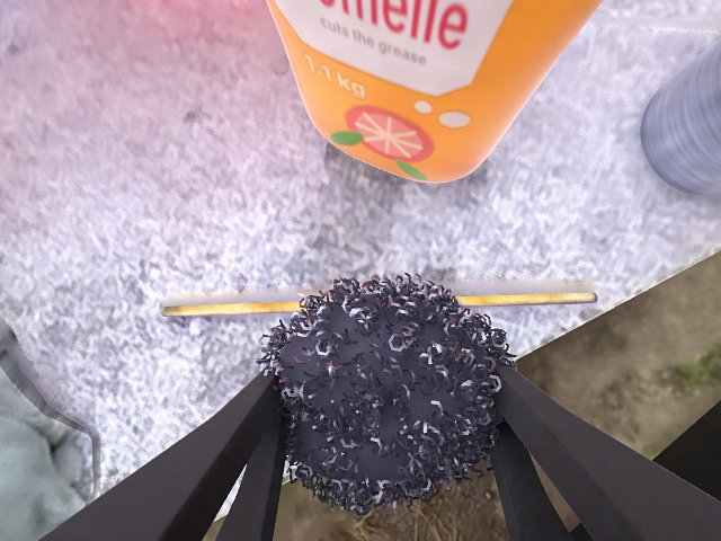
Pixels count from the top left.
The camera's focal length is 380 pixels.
### How far apart sideways are the gripper tips and the thin yellow-tan stick at pixel x=584, y=296, and in what direction in mm? Don't use digits.
right one hundred nine millimetres

### How far away from the viewer does the thin yellow-tan stick at pixel x=584, y=296 sit in mm? Don't use digits.
one hundred ninety-nine millimetres

